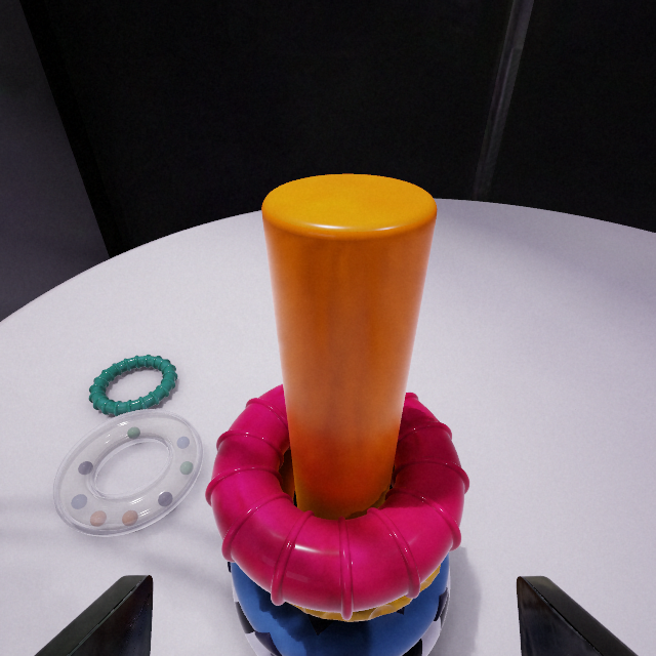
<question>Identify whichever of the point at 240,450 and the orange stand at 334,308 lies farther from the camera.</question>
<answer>point at 240,450</answer>
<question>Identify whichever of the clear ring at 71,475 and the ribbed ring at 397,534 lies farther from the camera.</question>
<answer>clear ring</answer>
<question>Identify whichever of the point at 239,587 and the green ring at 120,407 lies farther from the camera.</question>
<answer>green ring at 120,407</answer>
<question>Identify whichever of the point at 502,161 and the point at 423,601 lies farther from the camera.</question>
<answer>point at 502,161</answer>
